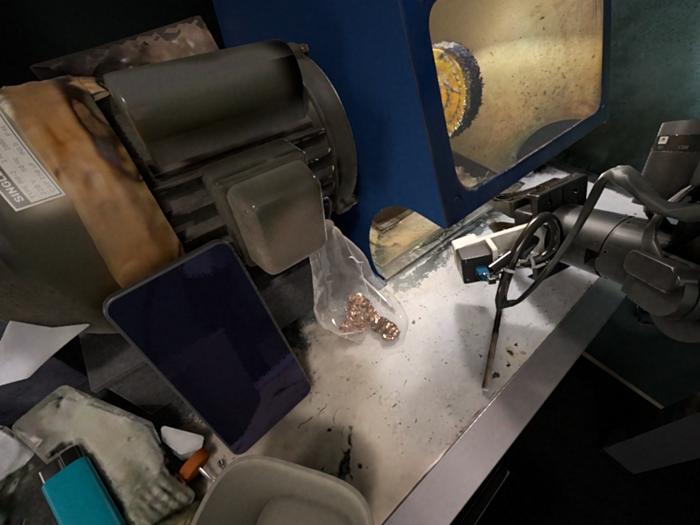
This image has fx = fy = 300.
The depth at the dark phone seen at (260,378) is 246 millimetres.
From the lens, the clear plastic bag seen at (345,271) is about 274 millimetres away.
In this image, the depth of the gray work glove seen at (127,467) is roughly 219 millimetres.
The camera is separated from the spot at (653,519) by 511 millimetres.
The distance between the lens and the spot at (114,304) is 173 millimetres.
Relative to the paper slip seen at (33,340), the spot at (539,456) is further back by 395 millimetres.
The distance from the camera to the spot at (593,152) is 519 millimetres.
From the lens, the spot at (459,303) is about 352 millimetres away.
